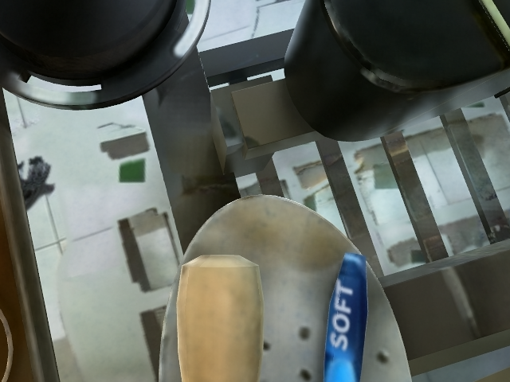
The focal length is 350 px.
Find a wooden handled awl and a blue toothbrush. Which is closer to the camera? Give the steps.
Wooden handled awl: pixel (222, 355), depth ≈ 7.7 cm
Blue toothbrush: pixel (350, 313), depth ≈ 9.9 cm
Depths: 7.7 < 9.9
Closer: wooden handled awl
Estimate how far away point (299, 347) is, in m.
0.11
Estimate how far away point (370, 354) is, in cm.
10.7
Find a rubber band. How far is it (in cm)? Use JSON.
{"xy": [6, 372], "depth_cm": 11.1}
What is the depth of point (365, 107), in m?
0.10
